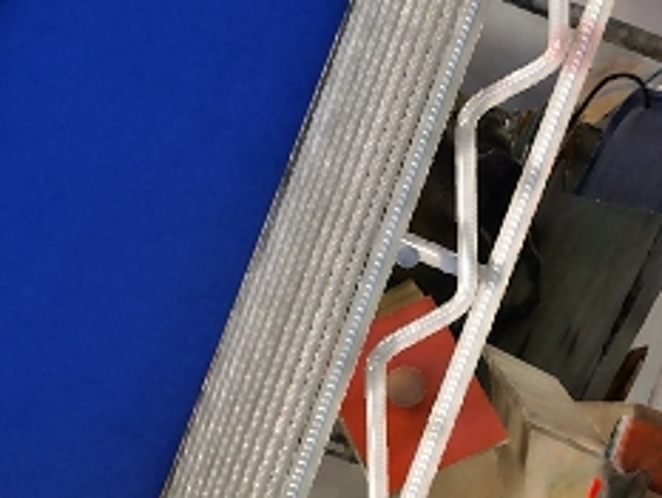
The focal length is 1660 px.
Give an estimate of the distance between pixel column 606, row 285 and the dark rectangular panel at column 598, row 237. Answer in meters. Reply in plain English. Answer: From pixel column 606, row 285 to the dark rectangular panel at column 598, row 237 it is 0.08 m.
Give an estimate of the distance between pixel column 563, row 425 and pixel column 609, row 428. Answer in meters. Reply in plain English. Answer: From pixel column 563, row 425 to pixel column 609, row 428 it is 0.06 m.
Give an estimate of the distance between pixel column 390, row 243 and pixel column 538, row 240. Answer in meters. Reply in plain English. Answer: From pixel column 390, row 243 to pixel column 538, row 240 it is 1.17 m.
